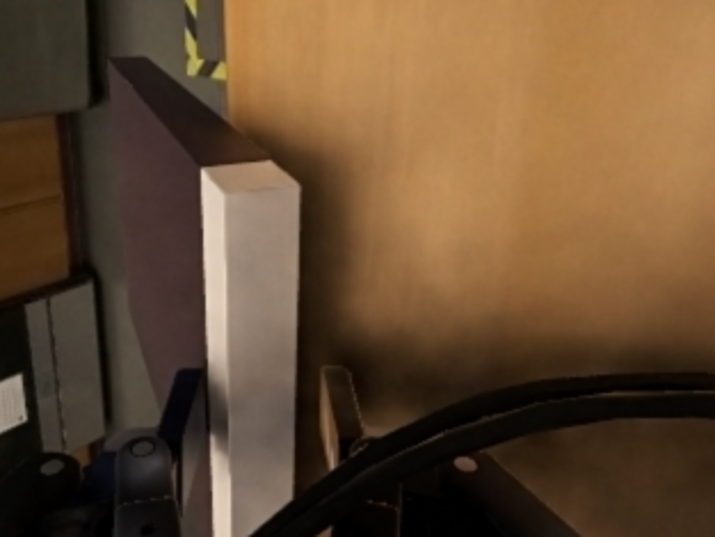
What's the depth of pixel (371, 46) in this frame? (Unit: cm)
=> 15.0 centimetres.
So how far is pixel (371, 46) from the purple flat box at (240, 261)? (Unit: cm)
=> 6.2 centimetres.
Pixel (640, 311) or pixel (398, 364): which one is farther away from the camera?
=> Pixel (398, 364).
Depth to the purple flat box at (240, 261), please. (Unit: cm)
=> 14.6 centimetres.
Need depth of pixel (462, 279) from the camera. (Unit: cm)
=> 15.7 centimetres.
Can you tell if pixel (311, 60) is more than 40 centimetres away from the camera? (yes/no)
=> No.
